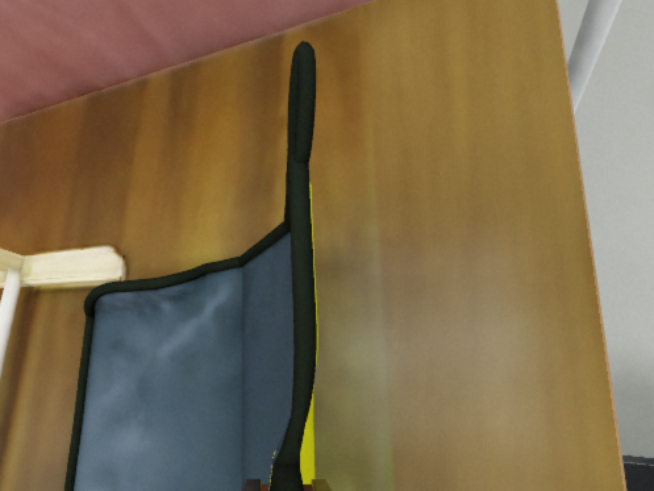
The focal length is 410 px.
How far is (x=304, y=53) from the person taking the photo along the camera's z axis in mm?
144

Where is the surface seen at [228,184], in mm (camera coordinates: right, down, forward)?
(-79, -46, 313)

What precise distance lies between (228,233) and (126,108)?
18.9 centimetres

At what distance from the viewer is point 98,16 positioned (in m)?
0.334

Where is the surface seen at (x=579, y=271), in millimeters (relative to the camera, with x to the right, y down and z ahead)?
(127, 15, 228)

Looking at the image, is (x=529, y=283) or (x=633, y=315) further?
(x=633, y=315)

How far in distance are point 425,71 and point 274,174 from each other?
0.400 ft

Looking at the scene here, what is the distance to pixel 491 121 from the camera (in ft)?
0.886

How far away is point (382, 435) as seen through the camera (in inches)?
8.80

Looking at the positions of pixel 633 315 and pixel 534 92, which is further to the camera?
pixel 633 315

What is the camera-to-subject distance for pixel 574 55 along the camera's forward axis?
0.486 metres

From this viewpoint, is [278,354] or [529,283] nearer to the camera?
[278,354]

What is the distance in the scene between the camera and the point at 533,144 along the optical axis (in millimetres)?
258

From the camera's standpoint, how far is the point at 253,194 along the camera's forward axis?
0.994ft

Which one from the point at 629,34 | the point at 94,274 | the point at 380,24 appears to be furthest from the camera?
the point at 629,34

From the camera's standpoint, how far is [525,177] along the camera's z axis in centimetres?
25.3

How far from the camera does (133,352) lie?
0.279 m

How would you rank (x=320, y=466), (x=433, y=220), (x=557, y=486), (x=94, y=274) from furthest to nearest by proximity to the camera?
(x=94, y=274)
(x=433, y=220)
(x=320, y=466)
(x=557, y=486)

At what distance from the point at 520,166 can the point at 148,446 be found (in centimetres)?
29.3

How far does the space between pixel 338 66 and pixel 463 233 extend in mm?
160

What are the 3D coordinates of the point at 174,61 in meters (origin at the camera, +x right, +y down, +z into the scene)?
(-0.149, -0.175, 0.387)

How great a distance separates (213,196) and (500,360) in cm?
22.4

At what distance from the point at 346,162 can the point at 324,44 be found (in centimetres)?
10.8
